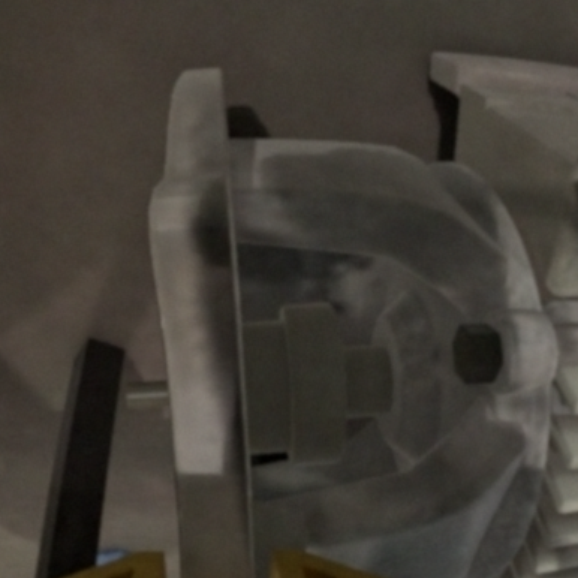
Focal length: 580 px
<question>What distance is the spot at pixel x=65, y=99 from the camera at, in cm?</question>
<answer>Somewhere near 21.4cm.</answer>
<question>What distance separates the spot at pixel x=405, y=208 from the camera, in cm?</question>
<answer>Roughly 13.5cm from the viewpoint.</answer>
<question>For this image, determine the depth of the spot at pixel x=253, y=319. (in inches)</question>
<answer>I'd say 10.0in.</answer>
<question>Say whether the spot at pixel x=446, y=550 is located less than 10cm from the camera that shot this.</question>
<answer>no</answer>
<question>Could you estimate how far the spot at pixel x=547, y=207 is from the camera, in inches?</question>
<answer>Maybe 5.4in.</answer>
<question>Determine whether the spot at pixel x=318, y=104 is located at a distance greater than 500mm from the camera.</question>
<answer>no</answer>
